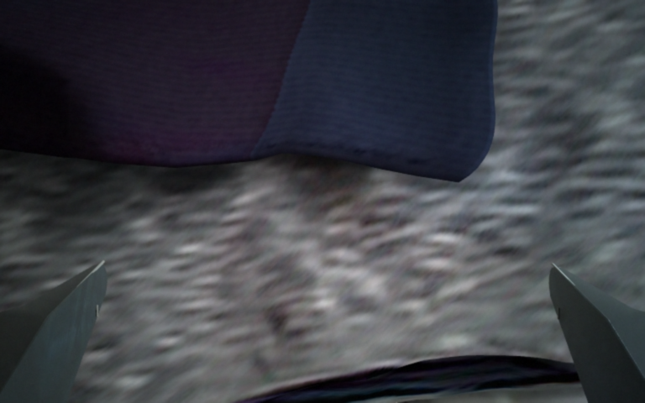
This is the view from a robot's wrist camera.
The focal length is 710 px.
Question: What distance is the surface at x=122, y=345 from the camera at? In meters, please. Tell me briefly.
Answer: Estimated at 0.261 meters.

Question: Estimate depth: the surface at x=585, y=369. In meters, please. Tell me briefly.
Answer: About 0.142 meters from the camera.

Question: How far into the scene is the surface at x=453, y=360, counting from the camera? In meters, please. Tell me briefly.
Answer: About 0.256 meters from the camera.

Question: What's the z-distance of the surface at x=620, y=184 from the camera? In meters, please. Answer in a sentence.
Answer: It's roughly 0.276 meters from the lens.

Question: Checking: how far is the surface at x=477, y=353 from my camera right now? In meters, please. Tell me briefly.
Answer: Somewhere near 0.251 meters.

